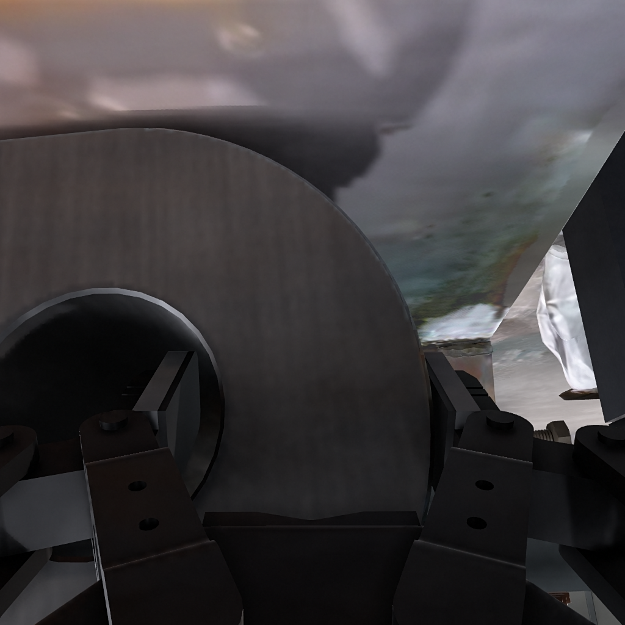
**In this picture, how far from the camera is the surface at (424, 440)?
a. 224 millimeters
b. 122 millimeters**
b. 122 millimeters

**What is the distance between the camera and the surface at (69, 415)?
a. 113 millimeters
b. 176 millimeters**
b. 176 millimeters

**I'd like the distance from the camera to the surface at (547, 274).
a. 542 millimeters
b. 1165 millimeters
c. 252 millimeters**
b. 1165 millimeters

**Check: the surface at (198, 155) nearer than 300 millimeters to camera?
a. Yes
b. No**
a. Yes

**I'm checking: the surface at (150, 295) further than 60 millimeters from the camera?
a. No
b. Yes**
b. Yes

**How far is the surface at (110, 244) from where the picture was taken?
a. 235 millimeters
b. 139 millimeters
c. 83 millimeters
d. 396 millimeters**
b. 139 millimeters

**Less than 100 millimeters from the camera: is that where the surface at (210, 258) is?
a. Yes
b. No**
b. No

